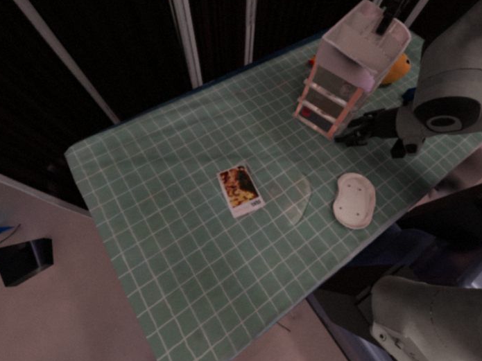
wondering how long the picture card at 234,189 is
142 millimetres
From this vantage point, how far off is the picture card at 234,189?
557 millimetres
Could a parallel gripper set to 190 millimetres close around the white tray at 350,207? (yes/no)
yes
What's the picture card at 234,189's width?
91 millimetres
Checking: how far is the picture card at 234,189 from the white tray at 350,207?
326 millimetres
